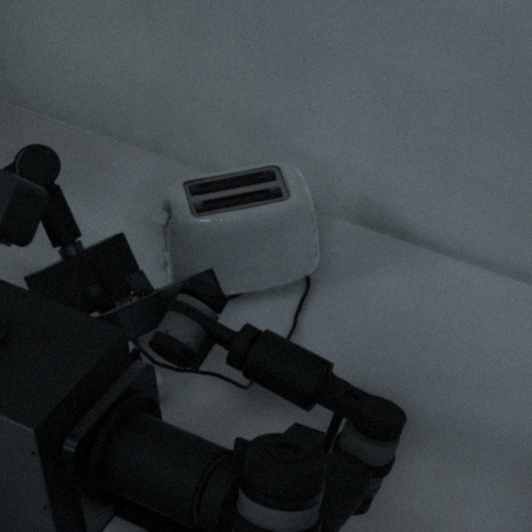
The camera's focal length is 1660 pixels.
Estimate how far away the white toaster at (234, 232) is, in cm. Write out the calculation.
True size ≈ 24.8 cm
Edge pixels: (161, 248), (314, 216)
Apparent size = √((314 − 161)² + (248 − 216)²) = 156 px
Distance from the camera = focal length × true size ÷ apparent size = 1660 × 24.8 ÷ 156 = 263.9 cm
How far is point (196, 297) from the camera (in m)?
2.058
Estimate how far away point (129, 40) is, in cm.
275.1
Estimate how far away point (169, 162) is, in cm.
287.3
